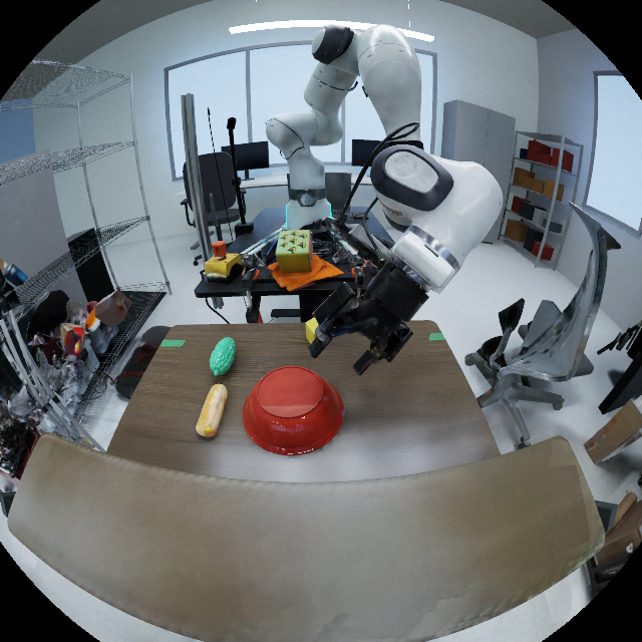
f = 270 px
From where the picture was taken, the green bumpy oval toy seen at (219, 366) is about 43.3 cm away.
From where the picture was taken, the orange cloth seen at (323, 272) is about 66.2 cm away.
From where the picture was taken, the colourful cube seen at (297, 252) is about 59.4 cm away.
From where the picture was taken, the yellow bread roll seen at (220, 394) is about 39.8 cm away.
